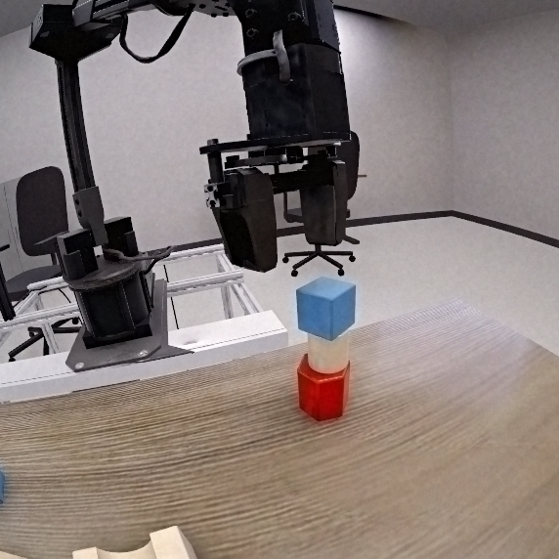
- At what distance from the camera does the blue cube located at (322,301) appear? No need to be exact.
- 19 centimetres
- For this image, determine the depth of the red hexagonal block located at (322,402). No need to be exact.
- 22 centimetres
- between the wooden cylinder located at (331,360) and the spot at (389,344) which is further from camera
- the spot at (389,344)
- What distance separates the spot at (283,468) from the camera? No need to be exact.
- 19 centimetres
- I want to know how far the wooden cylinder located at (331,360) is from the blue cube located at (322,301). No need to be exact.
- 5 centimetres
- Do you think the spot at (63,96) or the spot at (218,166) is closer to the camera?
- the spot at (218,166)
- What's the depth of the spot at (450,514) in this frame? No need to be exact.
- 13 centimetres
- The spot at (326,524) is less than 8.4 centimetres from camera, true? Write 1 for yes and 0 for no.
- 0
